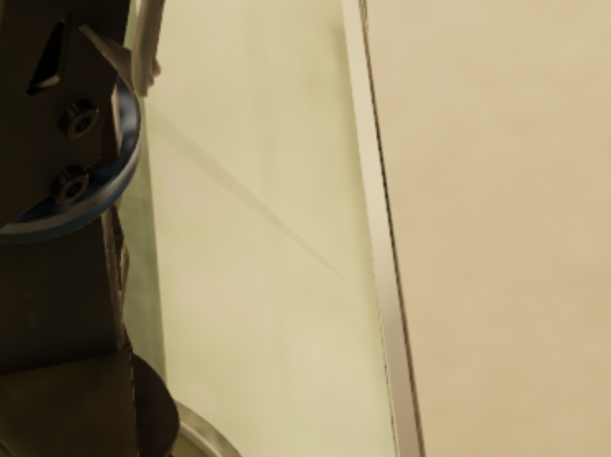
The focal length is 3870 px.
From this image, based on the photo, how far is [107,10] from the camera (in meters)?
0.588

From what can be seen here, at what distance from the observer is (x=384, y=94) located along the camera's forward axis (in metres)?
1.791

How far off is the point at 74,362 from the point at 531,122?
1.135 m

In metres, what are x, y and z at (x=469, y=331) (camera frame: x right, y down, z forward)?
(0.072, 0.045, 1.696)

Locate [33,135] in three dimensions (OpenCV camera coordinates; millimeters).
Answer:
(-42, -14, 596)

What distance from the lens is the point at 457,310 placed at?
1.704 metres

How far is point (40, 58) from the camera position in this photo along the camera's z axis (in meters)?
0.585

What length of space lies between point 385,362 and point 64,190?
0.211 m

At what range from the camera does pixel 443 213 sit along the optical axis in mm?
1742

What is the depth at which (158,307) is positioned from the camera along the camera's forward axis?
810mm

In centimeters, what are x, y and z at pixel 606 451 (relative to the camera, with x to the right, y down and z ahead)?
(12.9, 9.5, 165.2)

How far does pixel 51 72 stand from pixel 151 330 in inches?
8.28

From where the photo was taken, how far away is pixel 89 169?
620mm

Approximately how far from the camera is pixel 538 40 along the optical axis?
5.951 ft

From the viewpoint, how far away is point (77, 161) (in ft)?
1.991
